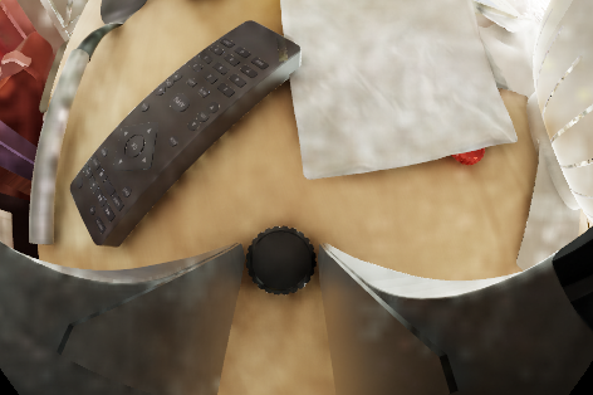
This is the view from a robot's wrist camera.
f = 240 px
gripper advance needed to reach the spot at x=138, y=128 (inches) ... 1.5
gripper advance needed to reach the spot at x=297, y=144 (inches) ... 1.9
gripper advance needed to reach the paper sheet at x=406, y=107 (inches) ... 2.4
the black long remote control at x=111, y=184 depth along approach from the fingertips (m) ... 0.014
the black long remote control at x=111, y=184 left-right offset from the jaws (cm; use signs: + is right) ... -9.1
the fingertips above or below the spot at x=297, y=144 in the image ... below
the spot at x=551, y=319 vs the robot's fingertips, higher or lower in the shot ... lower
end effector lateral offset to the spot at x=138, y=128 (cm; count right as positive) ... -7.9
